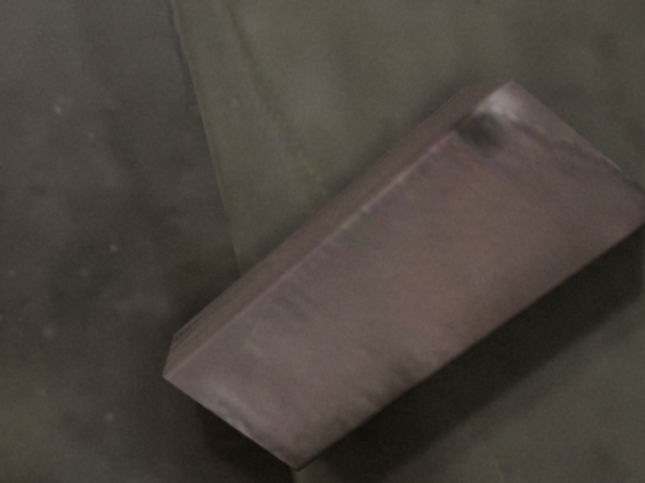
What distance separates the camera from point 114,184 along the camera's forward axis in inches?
14.03

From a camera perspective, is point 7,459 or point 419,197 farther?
point 7,459

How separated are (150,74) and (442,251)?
14.2 centimetres

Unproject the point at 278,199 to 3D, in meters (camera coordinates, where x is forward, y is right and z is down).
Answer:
(0.354, -0.017, -0.016)

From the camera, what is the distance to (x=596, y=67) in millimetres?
353

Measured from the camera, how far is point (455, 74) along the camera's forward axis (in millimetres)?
354

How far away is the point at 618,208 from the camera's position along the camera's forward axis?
288 mm

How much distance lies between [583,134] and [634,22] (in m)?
0.048

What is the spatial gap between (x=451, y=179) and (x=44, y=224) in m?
0.162

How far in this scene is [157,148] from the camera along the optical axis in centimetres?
35.7

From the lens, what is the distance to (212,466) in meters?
0.352

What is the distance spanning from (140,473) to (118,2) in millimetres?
180

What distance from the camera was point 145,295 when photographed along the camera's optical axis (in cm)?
35.5

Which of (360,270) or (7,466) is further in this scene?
(7,466)

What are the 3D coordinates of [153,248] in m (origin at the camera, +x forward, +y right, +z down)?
(0.355, -0.064, 0.003)

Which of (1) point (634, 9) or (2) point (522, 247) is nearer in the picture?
(2) point (522, 247)

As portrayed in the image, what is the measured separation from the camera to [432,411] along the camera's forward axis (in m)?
0.350
